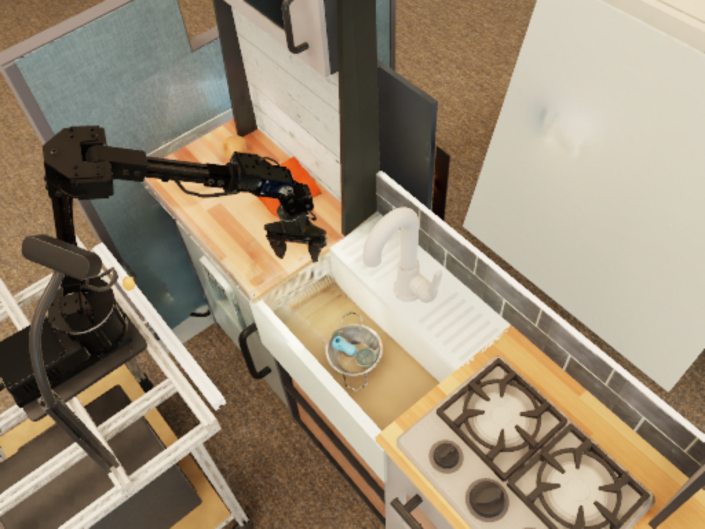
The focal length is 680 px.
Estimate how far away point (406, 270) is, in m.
1.071
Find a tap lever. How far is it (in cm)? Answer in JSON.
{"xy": [423, 292], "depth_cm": 106.7}
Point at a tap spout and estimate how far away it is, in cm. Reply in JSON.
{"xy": [386, 227], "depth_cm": 93.6}
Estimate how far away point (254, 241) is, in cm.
121.3
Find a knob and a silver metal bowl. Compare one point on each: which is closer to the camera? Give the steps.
Knob: at (481, 502), depth ≈ 89.4 cm
Silver metal bowl: at (349, 334), depth ≈ 119.5 cm
Comparison: 89.4 < 119.5
Answer: knob
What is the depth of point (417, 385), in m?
1.135
